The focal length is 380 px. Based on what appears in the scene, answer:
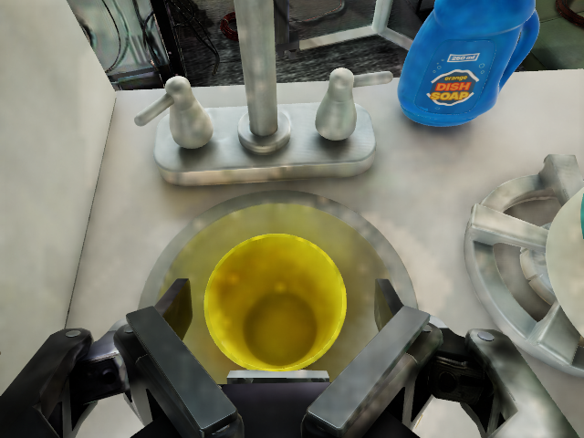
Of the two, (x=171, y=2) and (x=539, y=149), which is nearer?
(x=539, y=149)

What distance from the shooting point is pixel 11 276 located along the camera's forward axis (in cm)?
17.9

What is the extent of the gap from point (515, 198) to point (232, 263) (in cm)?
18.8

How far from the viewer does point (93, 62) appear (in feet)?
0.896

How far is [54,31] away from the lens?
0.226 m

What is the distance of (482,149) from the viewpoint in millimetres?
282

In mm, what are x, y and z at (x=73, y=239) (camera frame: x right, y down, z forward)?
(-136, 13, 234)

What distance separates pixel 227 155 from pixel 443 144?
160mm

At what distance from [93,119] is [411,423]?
27.0 centimetres

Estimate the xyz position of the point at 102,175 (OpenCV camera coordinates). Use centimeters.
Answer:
(-13.6, -3.1, 27.1)

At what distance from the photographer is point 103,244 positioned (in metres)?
0.245

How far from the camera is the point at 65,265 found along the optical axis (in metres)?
0.223

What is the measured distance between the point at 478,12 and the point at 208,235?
21.0cm

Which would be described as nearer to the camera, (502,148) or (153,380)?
(153,380)

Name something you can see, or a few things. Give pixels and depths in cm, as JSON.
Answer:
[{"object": "blue detergent bottle", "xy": [439, 88], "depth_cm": 25.5}, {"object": "yellow cup", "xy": [263, 276], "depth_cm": 26.0}]

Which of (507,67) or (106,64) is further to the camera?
(106,64)

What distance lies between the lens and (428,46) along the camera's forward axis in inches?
9.40

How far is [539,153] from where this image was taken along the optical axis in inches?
11.01
